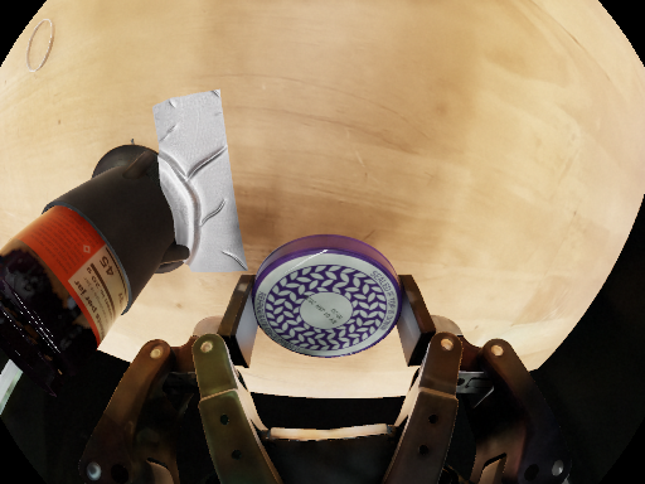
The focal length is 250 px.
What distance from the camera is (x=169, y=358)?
0.219 ft

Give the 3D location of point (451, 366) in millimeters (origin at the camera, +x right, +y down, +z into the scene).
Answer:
(39, 38, 63)

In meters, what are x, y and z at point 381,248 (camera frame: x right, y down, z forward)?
(0.041, 0.005, 0.173)

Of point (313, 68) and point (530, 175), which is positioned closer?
point (313, 68)

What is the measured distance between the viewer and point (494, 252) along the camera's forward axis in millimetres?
180

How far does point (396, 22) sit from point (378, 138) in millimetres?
73

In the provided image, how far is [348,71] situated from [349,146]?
4.5 centimetres

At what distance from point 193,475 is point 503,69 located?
0.738m

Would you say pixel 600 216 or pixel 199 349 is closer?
pixel 199 349

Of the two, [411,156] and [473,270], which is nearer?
[411,156]

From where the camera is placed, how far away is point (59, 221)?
0.227 ft

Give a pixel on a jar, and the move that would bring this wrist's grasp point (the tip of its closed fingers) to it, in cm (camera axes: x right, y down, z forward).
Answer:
(57, 315), offset (-10.2, 0.9, -6.7)

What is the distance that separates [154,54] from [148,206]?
96 millimetres

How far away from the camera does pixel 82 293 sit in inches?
2.73

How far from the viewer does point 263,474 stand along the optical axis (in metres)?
0.036

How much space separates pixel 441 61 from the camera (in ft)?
0.363

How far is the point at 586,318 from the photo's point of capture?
27.5cm

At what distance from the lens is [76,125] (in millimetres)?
112
